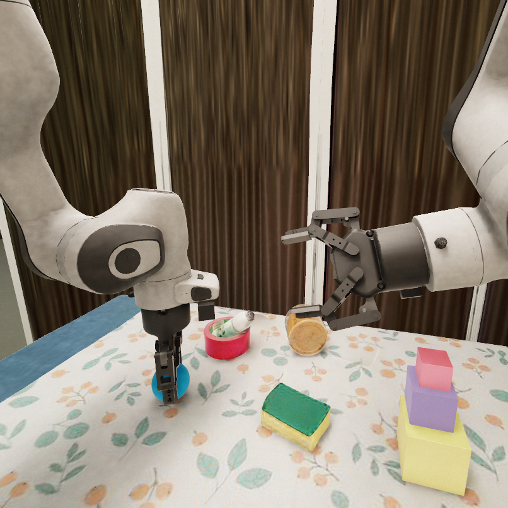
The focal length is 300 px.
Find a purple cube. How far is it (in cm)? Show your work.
Pixel: (426, 409)
Edge pixels: (404, 395), (458, 402)
Size in the image = √((458 - 404)² + (402 - 395)²) = 54 px
True size ≈ 7.2 cm
Depth = focal length × true size / size in the image = 300 × 7.2 / 54 = 40.0 cm
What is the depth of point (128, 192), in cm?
42.4
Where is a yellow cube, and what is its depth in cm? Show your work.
Pixel: (433, 450)
Edge pixels: (397, 439), (471, 451)
Size in the image = √((471 - 397)² + (451 - 439)²) = 75 px
True size ≈ 9.5 cm
Depth = focal length × true size / size in the image = 300 × 9.5 / 75 = 38.0 cm
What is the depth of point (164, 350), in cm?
45.2
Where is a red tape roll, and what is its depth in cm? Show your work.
Pixel: (241, 343)
Edge pixels: (204, 339), (250, 336)
Size in the image = √((250 - 204)² + (339 - 336)²) = 46 px
True size ≈ 9.7 cm
Depth = focal length × true size / size in the image = 300 × 9.7 / 46 = 63.3 cm
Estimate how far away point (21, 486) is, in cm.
38.2
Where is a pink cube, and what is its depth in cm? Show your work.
Pixel: (428, 376)
Edge pixels: (431, 388), (436, 349)
Size in the image = √((436 - 431)² + (388 - 349)²) = 39 px
True size ≈ 4.8 cm
Depth = focal length × true size / size in the image = 300 × 4.8 / 39 = 36.9 cm
